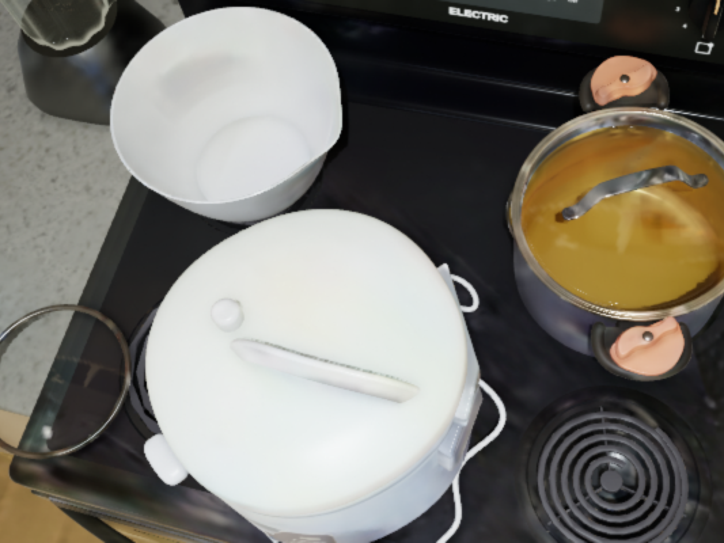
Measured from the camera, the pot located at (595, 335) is 33.2 inches away.
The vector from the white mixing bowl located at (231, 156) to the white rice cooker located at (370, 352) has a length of 18.6 inches.
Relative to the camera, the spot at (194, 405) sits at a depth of 29.4 inches.
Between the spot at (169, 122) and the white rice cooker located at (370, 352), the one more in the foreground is the white rice cooker located at (370, 352).
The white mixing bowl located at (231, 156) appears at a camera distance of 44.7 inches.
